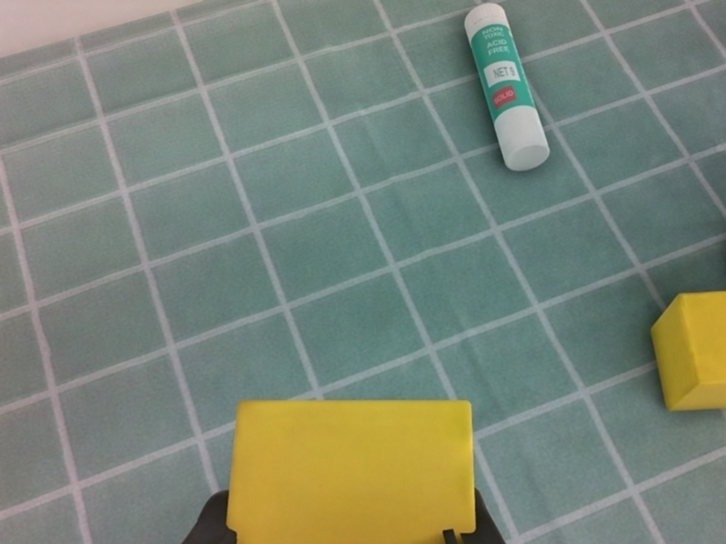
Q1. How much approach distance remains between the fingertips and the yellow cube at (x=697, y=358)?
A1. 13.3 cm

Q2. left or right of the gripper, the yellow cube at (x=697, y=358)?
A2. right

